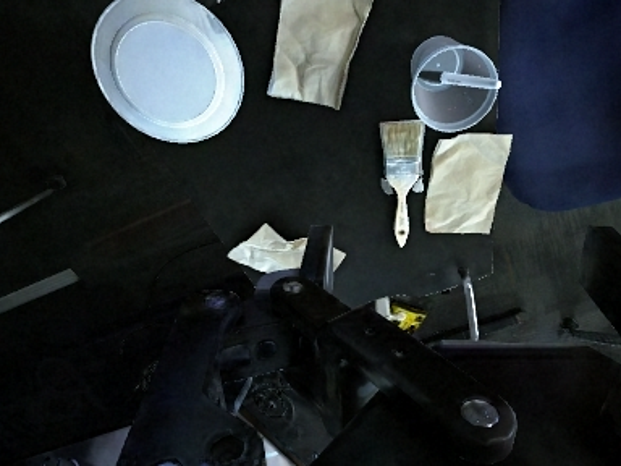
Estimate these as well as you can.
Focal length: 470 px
Which would the camera see as farther away: the napkin located at (448, 204) or the white plate located at (135, 42)?
the napkin

For a two-finger grasp, how wide is the napkin located at (448, 204), in millimeters?
105 mm

camera to the paint brush distance pls
[millimeters]
650 mm

Estimate how far from the lens the tan napkin located at (309, 47) is. [millimeters]
586 mm

